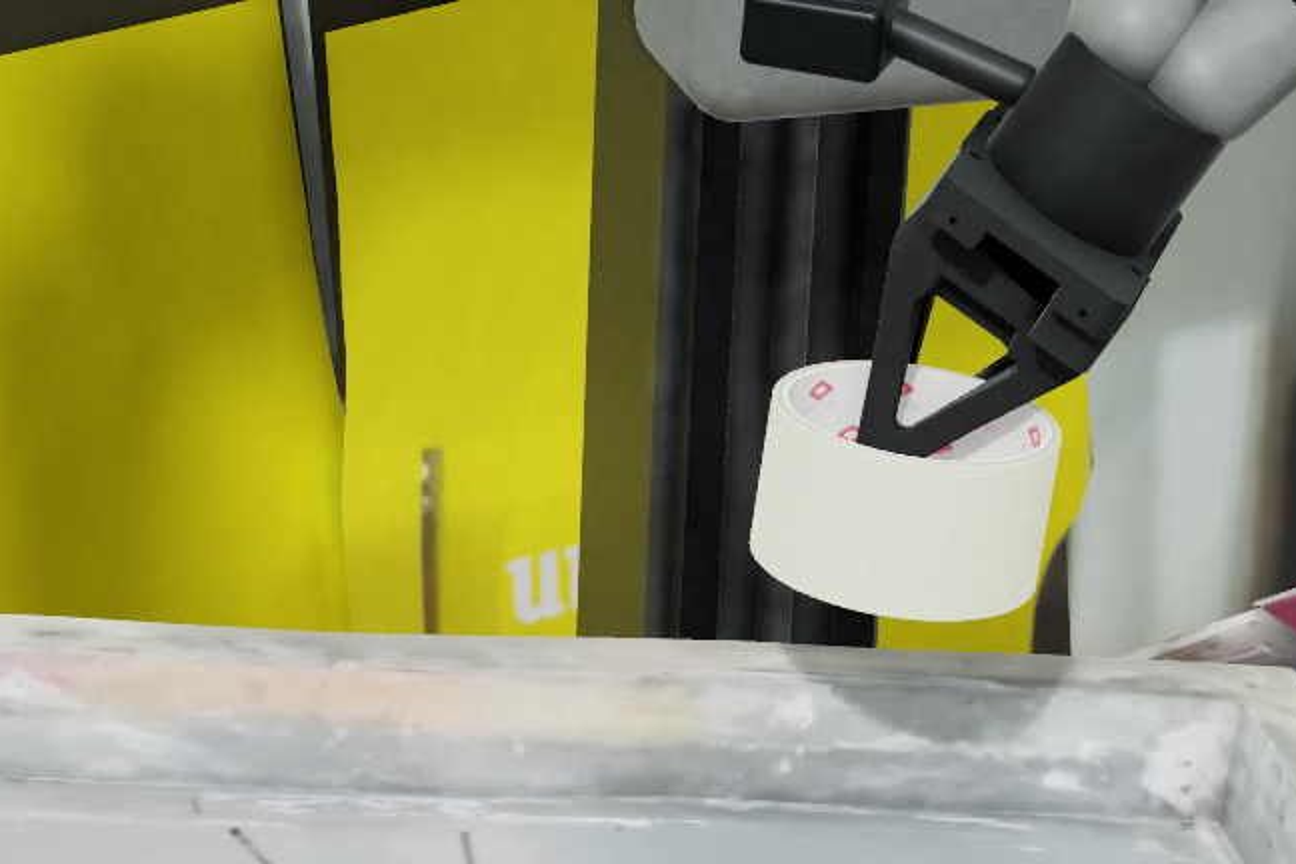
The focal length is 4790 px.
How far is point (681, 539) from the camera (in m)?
1.91
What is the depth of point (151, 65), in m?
2.36
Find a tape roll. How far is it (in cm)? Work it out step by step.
Location: (915, 567)
Opposite edges: (760, 468), (1047, 518)
Apparent span = √((1047 − 760)² + (518 − 468)²) = 291 px
Real span ≈ 8.4 cm
Distance = focal length × real span ÷ apparent span = 4790 × 8.4 ÷ 291 = 138.3 cm
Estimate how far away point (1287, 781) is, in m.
1.43
